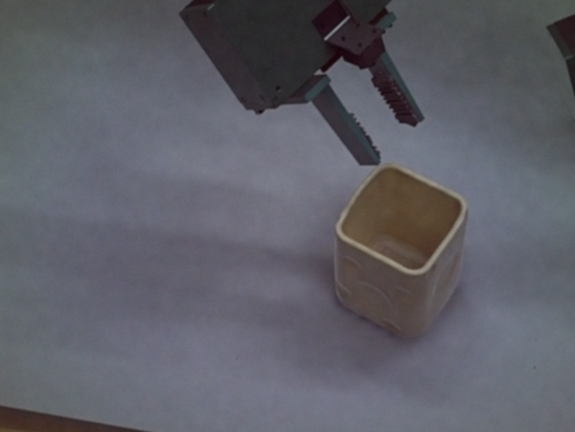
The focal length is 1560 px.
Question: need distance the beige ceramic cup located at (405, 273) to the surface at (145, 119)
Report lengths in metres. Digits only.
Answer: 0.32

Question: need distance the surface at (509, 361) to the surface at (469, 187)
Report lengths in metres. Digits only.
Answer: 0.16

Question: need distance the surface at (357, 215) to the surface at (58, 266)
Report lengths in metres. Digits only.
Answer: 0.26

